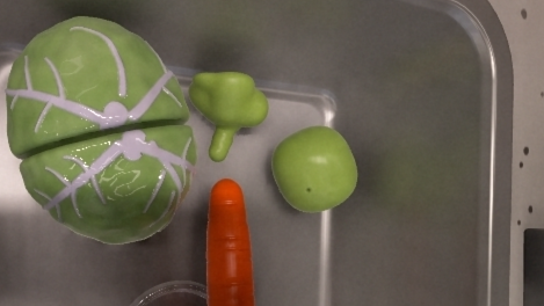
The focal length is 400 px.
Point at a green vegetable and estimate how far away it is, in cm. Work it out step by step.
Location: (239, 101)
Edge pixels: (206, 118), (266, 97)
Apparent size = √((266 − 206)² + (118 − 97)²) = 64 px
Physical size ≈ 2.5 cm
Depth = focal length × physical size / apparent size = 400 × 2.5 / 64 = 15.6 cm
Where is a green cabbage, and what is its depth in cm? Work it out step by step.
Location: (116, 144)
Edge pixels: (57, 24), (143, 239)
Apparent size = √((143 − 57)² + (239 − 24)²) = 232 px
Physical size ≈ 6.4 cm
Depth = focal length × physical size / apparent size = 400 × 6.4 / 232 = 11.0 cm
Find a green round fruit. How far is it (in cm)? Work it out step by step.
Location: (314, 159)
Edge pixels: (296, 132), (333, 207)
Apparent size = √((333 − 296)² + (207 − 132)²) = 84 px
Physical size ≈ 3.3 cm
Depth = focal length × physical size / apparent size = 400 × 3.3 / 84 = 15.7 cm
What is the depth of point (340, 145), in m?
0.156
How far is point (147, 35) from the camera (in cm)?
13.7
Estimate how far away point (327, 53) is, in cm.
15.4
